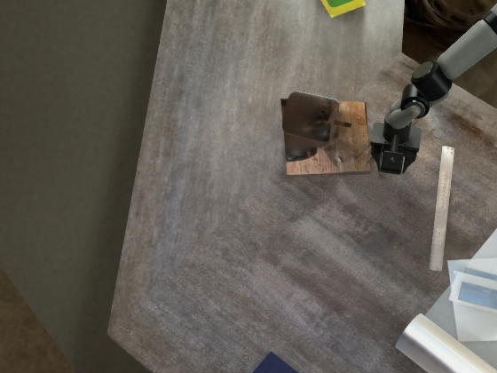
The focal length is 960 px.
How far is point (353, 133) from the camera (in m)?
2.178
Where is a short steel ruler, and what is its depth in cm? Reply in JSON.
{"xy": [440, 230], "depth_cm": 204.8}
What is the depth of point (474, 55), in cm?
186.3
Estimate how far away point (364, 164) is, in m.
2.130
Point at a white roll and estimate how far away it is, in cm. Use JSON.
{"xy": [460, 364], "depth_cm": 181.9}
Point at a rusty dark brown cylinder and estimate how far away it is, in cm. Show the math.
Pixel: (319, 125)
Edges: (284, 111), (351, 125)
Size in pixels = √((351 - 284)² + (125 - 111)²) = 68 px
True size ≈ 15.3 cm
Depth = focal length × true size / size in pixels = 960 × 15.3 / 68 = 216.0 cm
